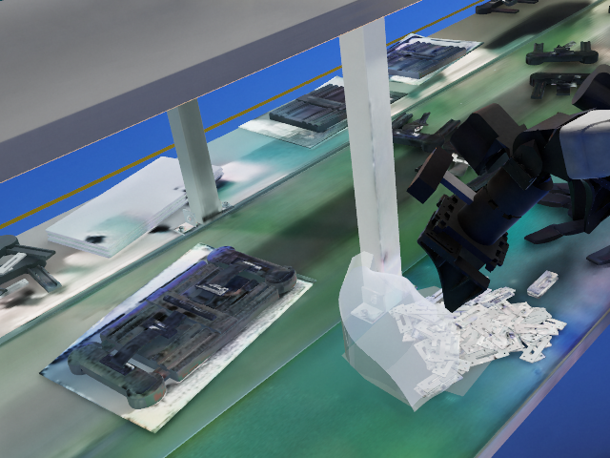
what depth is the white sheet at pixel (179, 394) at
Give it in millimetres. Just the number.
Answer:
966
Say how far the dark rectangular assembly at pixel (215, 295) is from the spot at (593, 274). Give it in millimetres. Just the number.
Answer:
580
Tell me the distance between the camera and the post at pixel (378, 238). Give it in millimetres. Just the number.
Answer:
1003
